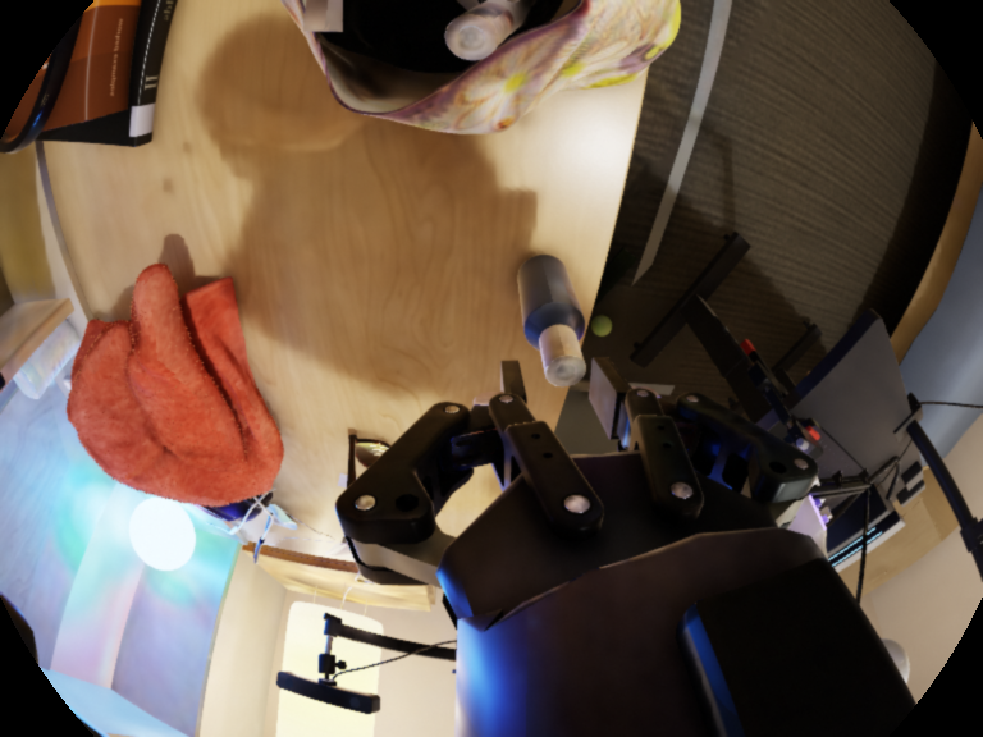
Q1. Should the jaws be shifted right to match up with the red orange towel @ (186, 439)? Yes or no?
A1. No.

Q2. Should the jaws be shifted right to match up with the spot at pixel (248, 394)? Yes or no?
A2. No.

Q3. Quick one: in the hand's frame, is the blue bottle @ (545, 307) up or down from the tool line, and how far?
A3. Up 0.024 meters.

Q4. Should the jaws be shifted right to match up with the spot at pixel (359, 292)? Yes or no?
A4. No.

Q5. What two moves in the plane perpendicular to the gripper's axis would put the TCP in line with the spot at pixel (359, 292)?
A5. Left 0.128 meters, up 0.020 meters.

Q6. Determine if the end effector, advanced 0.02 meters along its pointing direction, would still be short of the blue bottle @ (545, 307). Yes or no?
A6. Yes.

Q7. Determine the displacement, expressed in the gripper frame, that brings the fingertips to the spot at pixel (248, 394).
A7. Left 0.261 meters, down 0.072 meters, forward 0.117 meters.

